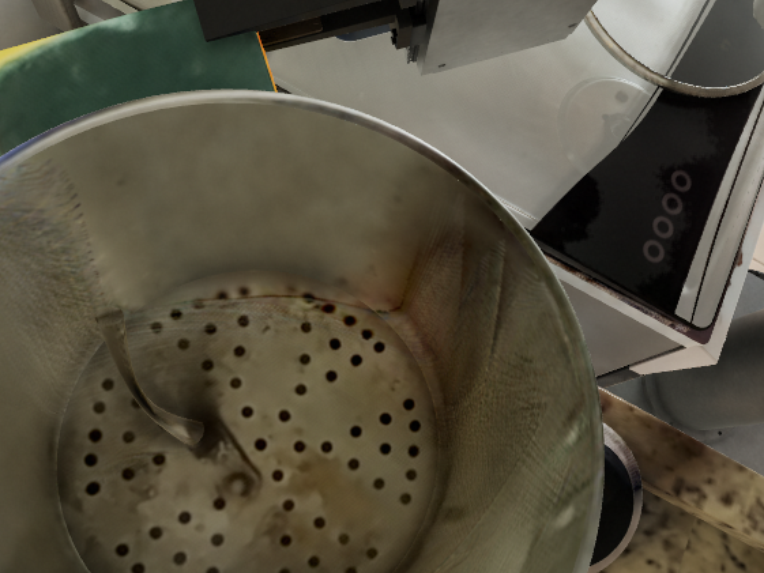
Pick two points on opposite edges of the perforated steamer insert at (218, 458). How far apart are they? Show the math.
Physical size ~ 13.2 cm
Endpoints: (57, 458), (438, 458)
Size in pixels = 438 - 57 = 381 px
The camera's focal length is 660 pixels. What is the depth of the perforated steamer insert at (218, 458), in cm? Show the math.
Distance from the camera = focal length * physical size / size in pixels = 660 * 13.2 / 381 = 22.9 cm
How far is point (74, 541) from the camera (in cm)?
21.7
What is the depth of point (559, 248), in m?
0.446
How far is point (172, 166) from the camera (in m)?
0.192
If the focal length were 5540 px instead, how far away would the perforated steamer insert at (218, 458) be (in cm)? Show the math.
Distance from the camera = focal length * physical size / size in pixels = 5540 * 13.2 / 381 = 191.9 cm
